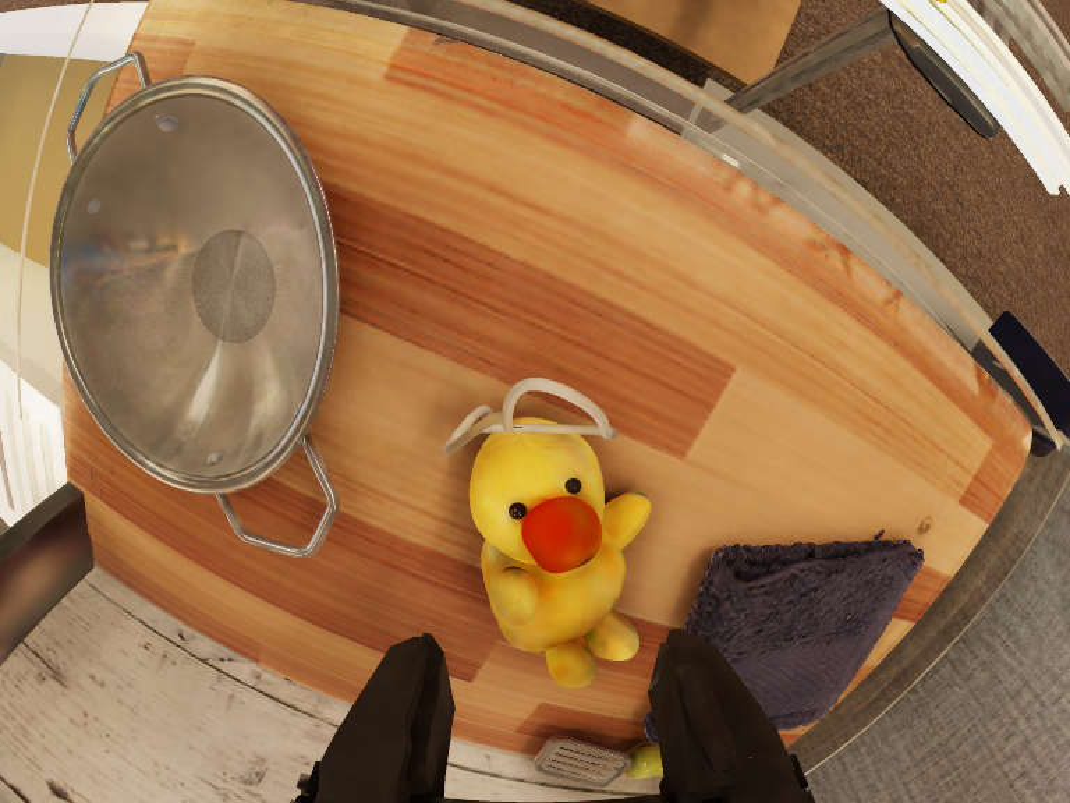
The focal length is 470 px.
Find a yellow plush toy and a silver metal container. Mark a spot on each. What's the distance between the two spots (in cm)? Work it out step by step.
Yellow plush toy: at (524, 492), depth ≈ 9.9 cm
Silver metal container: at (156, 201), depth ≈ 9.4 cm
Difference across the image ≈ 12.7 cm
Depth difference = 9.9 − 9.4 = 0.5 cm
Total distance = √(difference across the image² + depth difference²) = √(12.7² + 0.5²) = 12.7 cm
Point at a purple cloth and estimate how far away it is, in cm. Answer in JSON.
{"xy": [776, 648], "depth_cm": 15.0}
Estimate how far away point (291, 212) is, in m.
0.100
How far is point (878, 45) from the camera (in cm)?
19.1
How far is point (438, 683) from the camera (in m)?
0.085
